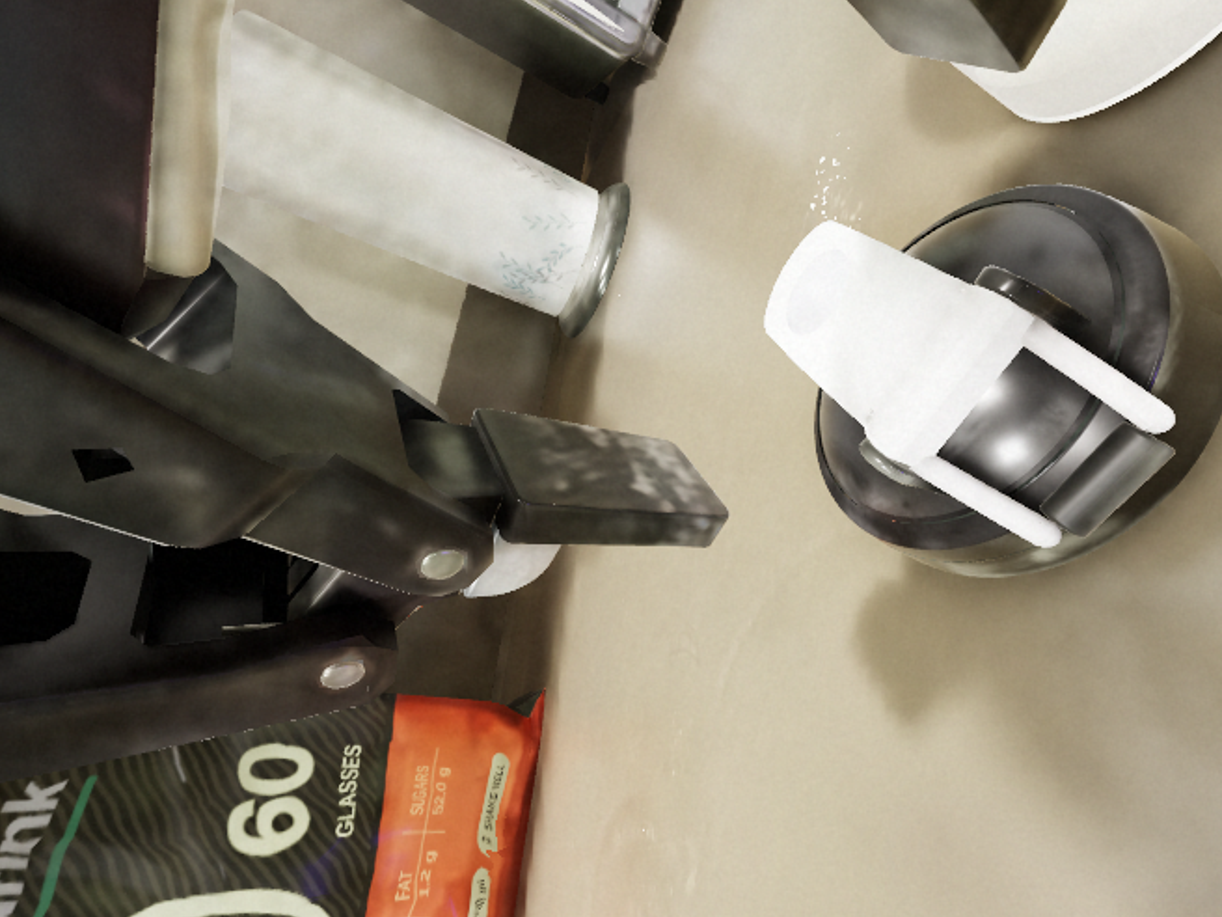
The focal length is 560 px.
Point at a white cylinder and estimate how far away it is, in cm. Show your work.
Position in the image: (457, 209)
Edge pixels: (359, 240), (427, 102)
Size in the image = √((427 - 359)² + (240 - 102)²) = 154 px
Physical size ≈ 12.5 cm
Depth = focal length × physical size / size in the image = 560 × 12.5 / 154 = 45.5 cm
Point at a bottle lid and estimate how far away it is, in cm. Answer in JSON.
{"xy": [1070, 360], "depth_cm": 10.1}
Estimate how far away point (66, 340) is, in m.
0.034
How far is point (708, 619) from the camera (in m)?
0.238
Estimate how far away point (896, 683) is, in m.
0.153
